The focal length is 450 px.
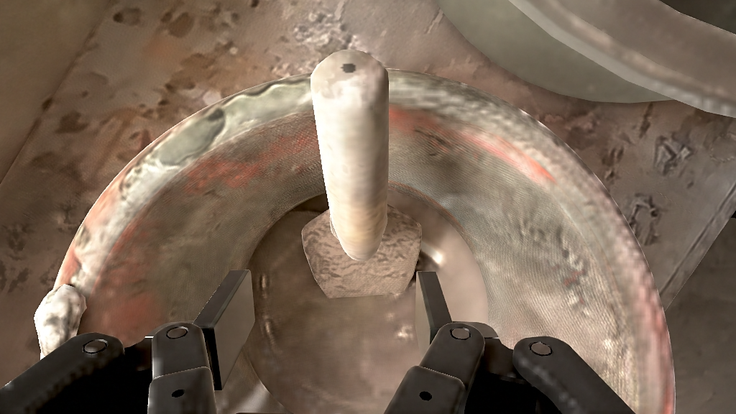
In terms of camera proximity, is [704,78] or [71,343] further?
[704,78]

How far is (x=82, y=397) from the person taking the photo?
0.11m

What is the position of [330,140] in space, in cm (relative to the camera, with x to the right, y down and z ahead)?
(-1.4, -2.5, 17.1)

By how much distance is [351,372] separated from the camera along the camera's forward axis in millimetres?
364

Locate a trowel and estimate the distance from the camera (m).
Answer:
(388, 254), 0.330 m

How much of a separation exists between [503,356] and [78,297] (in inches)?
7.52

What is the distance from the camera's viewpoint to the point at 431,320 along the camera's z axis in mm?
126

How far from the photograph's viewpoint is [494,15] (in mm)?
285

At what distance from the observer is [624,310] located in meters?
0.20

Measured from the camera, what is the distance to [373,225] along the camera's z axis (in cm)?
22.5

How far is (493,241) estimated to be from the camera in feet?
0.98

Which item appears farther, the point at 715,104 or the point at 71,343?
the point at 715,104

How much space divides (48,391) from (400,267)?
0.860 feet

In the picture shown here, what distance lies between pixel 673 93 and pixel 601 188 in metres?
0.05

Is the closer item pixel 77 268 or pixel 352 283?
pixel 77 268

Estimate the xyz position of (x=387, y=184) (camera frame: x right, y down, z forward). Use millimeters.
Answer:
(9, -10, 210)

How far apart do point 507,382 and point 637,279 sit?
0.13 meters

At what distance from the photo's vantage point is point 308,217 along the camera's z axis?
35.3 cm
